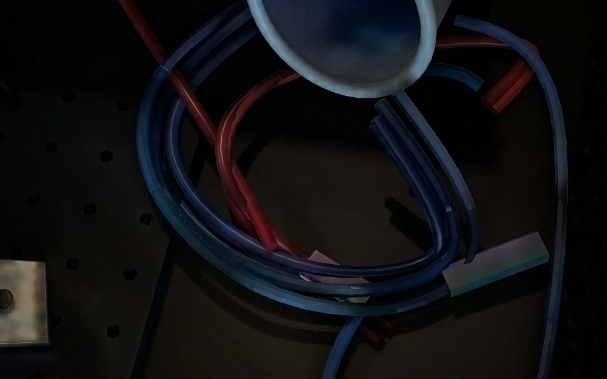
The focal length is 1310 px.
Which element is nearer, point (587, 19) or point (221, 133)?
point (221, 133)

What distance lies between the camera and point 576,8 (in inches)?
23.21

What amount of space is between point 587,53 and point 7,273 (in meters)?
0.269

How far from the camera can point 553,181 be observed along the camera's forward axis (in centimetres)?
55.5

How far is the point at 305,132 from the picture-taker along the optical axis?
1.893 feet

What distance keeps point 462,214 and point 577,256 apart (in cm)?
76.0

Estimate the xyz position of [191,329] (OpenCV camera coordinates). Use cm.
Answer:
(-4.7, 5.8, 54.4)

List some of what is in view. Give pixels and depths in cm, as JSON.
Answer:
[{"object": "blue coiled tubing", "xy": [144, 108], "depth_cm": 55.0}]

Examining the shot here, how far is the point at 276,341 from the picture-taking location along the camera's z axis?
21.18 inches

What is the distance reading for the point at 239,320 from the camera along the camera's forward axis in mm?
543

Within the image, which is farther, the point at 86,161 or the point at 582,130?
the point at 582,130

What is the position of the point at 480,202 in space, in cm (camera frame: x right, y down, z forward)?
(7.5, 0.6, 55.5)

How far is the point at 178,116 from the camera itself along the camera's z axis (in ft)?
1.854

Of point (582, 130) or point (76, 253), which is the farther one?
point (582, 130)

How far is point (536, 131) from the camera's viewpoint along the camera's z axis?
56.6cm

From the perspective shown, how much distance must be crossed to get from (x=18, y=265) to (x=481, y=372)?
195 mm

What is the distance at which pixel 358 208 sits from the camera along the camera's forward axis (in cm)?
55.9

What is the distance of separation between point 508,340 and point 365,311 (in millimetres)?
60
